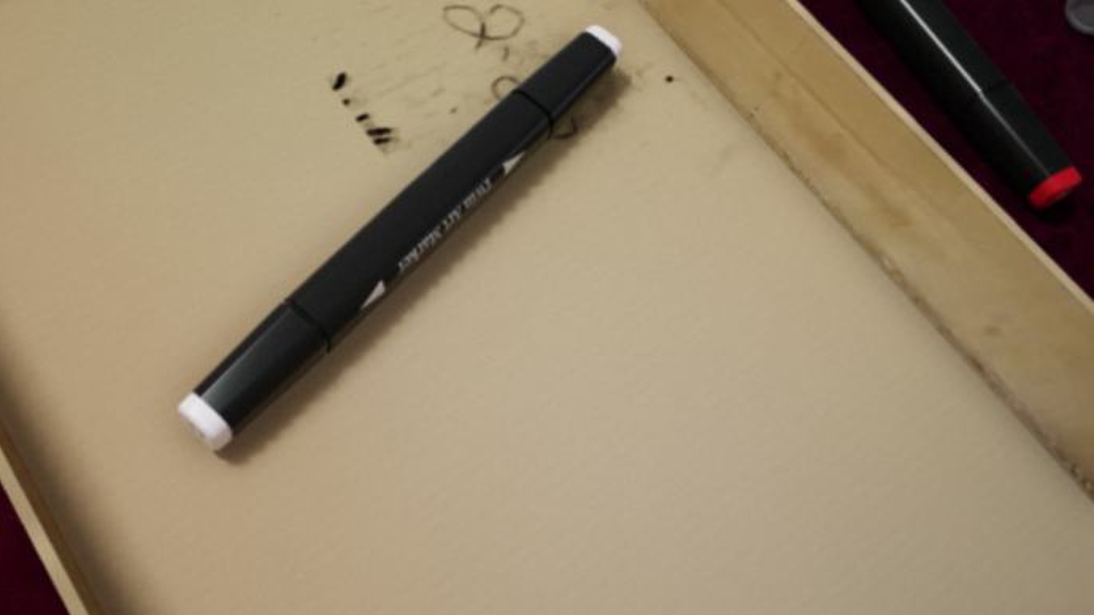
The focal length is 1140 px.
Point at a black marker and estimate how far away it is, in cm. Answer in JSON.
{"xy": [358, 272], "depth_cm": 26.0}
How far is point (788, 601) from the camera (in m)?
0.252
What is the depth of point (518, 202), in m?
0.290
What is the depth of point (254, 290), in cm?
27.1
